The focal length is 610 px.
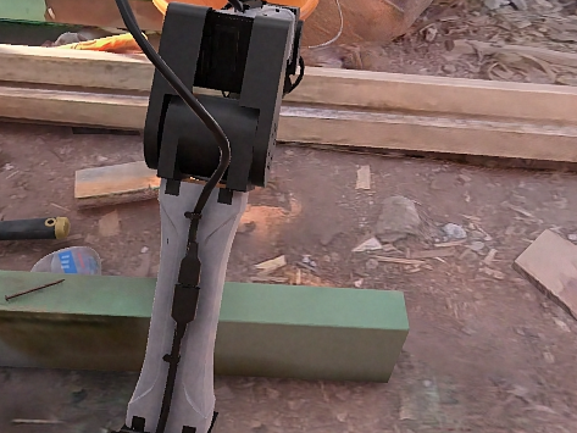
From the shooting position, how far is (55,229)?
0.77 meters

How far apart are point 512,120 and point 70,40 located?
0.70 metres

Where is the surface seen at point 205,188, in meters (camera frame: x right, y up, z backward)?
(-0.058, 0.019, -0.422)

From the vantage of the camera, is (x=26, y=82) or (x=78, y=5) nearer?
(x=26, y=82)

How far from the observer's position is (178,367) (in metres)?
0.45

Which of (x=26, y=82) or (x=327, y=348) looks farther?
(x=26, y=82)

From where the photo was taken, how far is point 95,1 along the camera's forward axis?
38.11 inches

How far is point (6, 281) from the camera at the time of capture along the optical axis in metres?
0.63

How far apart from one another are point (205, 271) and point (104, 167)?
0.46m

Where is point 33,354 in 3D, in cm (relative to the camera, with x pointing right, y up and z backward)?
(-27.9, -15.1, -65.7)

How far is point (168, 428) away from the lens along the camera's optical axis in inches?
18.01

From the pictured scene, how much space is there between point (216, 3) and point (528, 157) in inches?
22.59

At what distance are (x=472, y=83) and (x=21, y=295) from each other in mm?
676

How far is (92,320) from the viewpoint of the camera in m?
0.61

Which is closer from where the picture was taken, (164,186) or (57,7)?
(164,186)

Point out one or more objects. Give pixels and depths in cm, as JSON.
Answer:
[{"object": "brown plywood scrap", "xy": [561, 271], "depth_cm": 83.7}, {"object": "small wooden plank", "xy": [88, 189], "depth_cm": 81.2}]

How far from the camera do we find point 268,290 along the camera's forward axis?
0.65 metres

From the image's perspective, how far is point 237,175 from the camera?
1.426ft
